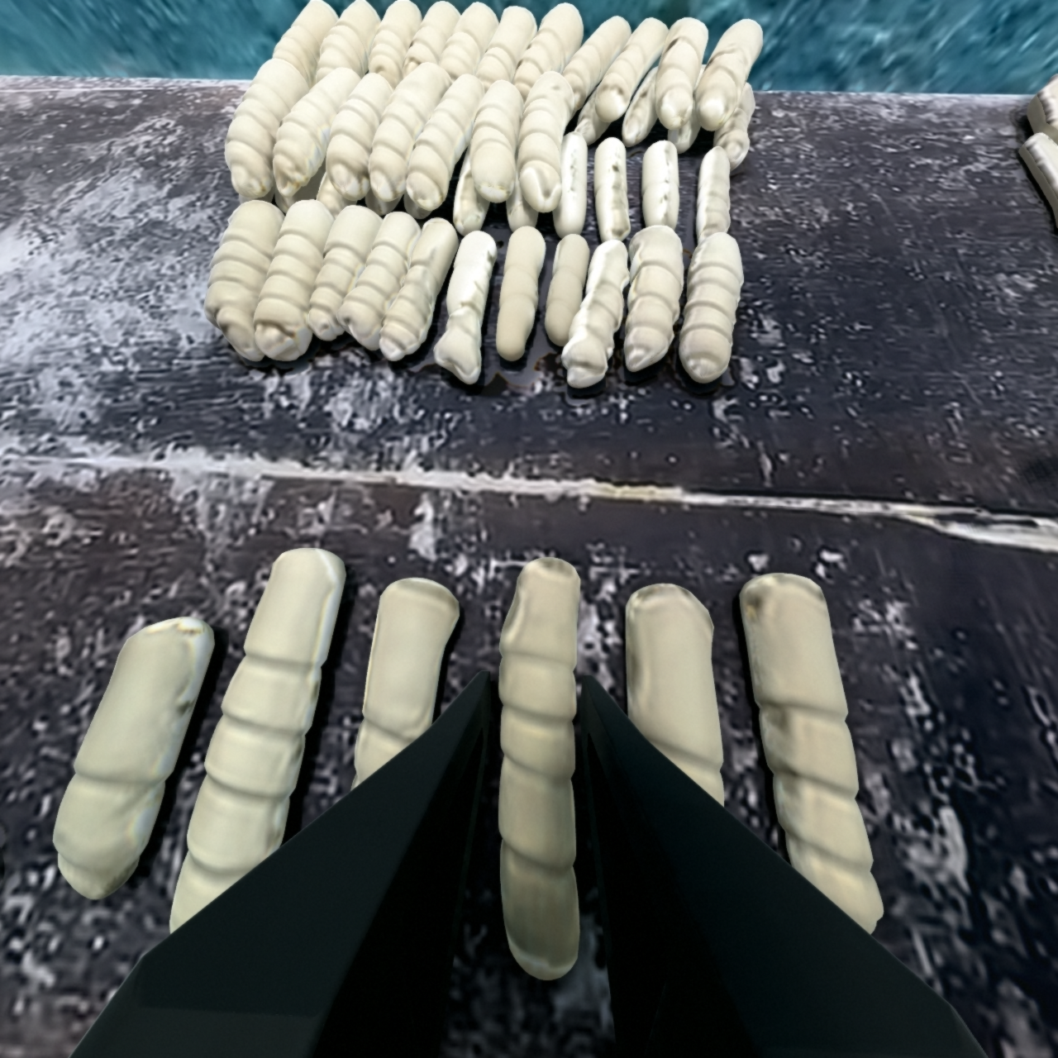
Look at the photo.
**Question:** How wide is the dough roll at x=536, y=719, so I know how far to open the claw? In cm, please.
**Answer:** 2.0 cm

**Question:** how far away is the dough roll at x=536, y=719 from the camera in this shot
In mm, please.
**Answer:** 93 mm

